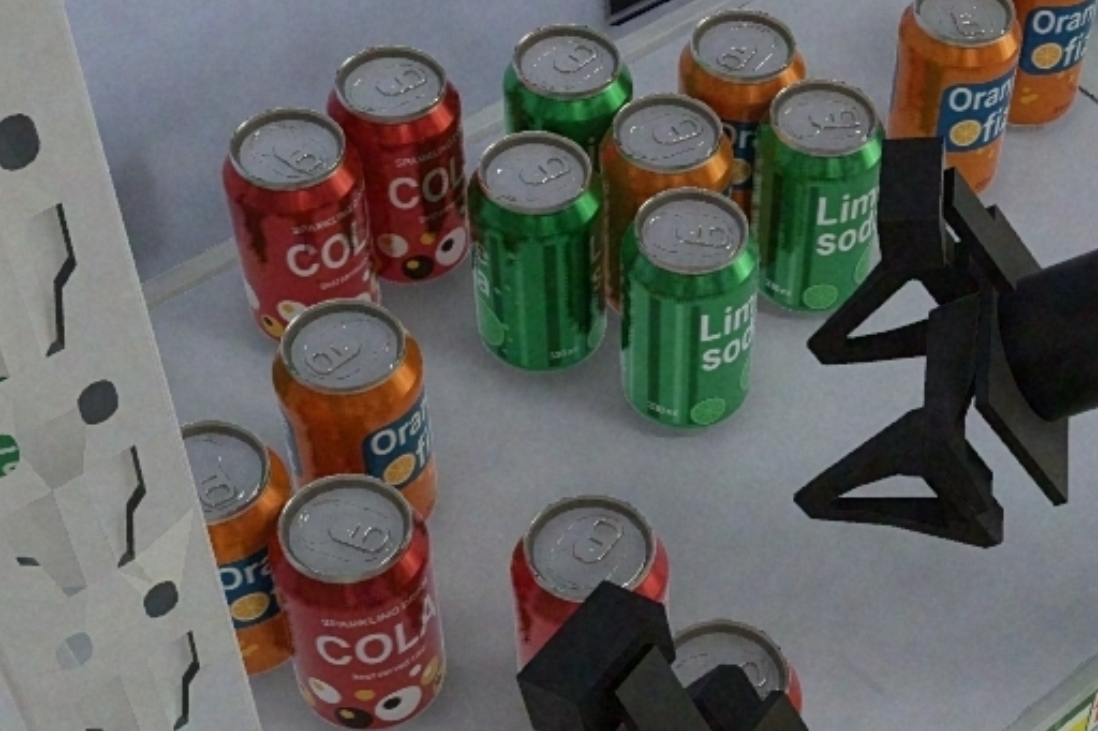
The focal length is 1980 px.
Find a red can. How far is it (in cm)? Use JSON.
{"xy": [350, 631], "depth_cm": 81.3}
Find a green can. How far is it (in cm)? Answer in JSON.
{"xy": [687, 363], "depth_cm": 95.5}
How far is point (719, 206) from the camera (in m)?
0.945
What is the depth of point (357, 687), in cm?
84.6
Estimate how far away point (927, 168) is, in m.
0.697
